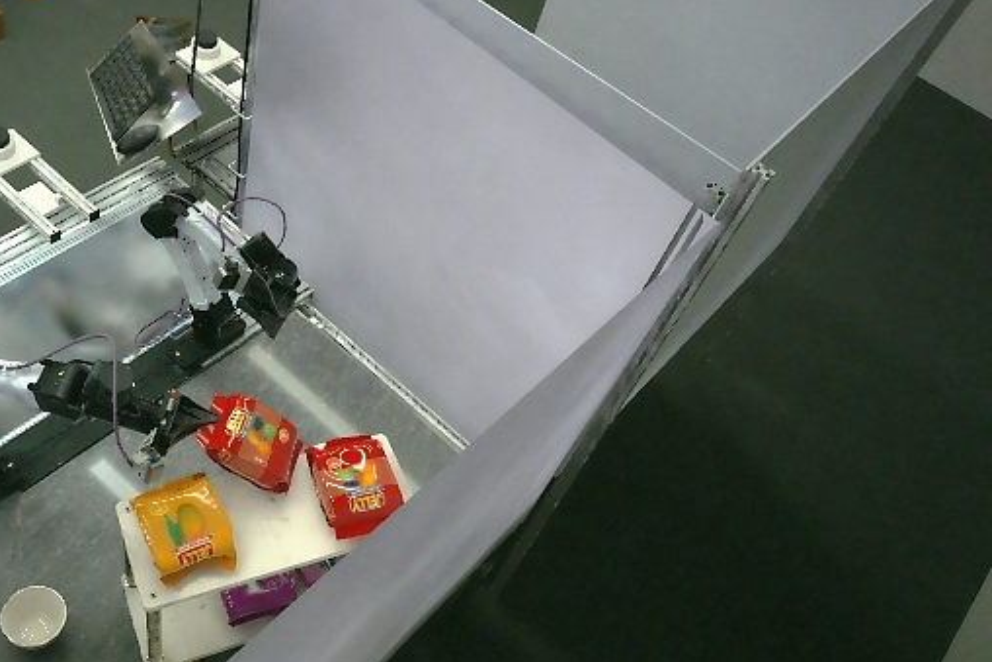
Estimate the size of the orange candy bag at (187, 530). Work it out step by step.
True size ≈ 15.2 cm
Edge pixels: (169, 482), (201, 565)
Apparent size = √((201 - 169)² + (565 - 482)²) = 89 px
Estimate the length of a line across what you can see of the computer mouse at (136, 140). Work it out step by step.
True size ≈ 10.8 cm
Edge pixels: (117, 150), (161, 128)
Apparent size = √((161 - 117)² + (150 - 128)²) = 49 px
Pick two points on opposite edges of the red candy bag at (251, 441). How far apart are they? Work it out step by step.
True size ≈ 13.9 cm
Edge pixels: (233, 474), (271, 408)
Apparent size = √((271 - 233)² + (474 - 408)²) = 76 px
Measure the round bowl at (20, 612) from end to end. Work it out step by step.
True size ≈ 11.2 cm
Edge pixels: (12, 595), (54, 638)
Apparent size = √((54 - 12)² + (638 - 595)²) = 60 px
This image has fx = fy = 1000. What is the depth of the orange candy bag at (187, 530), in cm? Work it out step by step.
Depth = focal length × true size / apparent size = 1000 × 15.2 / 89 = 170.8 cm
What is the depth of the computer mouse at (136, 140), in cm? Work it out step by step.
Depth = focal length × true size / apparent size = 1000 × 10.8 / 49 = 220.4 cm
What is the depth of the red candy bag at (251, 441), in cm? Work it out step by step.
Depth = focal length × true size / apparent size = 1000 × 13.9 / 76 = 182.9 cm
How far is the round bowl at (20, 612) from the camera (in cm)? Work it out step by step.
Depth = focal length × true size / apparent size = 1000 × 11.2 / 60 = 186.7 cm
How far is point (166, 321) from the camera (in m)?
2.371
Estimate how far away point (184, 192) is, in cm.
205.2
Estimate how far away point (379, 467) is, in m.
1.743
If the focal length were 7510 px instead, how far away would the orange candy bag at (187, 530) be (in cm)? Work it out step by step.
Depth = focal length × true size / apparent size = 7510 × 15.2 / 89 = 1282.6 cm
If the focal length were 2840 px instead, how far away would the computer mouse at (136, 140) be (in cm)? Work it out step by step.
Depth = focal length × true size / apparent size = 2840 × 10.8 / 49 = 626.0 cm
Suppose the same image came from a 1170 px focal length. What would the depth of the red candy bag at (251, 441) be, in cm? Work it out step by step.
Depth = focal length × true size / apparent size = 1170 × 13.9 / 76 = 214.0 cm
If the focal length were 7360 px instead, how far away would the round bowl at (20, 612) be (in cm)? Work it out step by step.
Depth = focal length × true size / apparent size = 7360 × 11.2 / 60 = 1373.9 cm
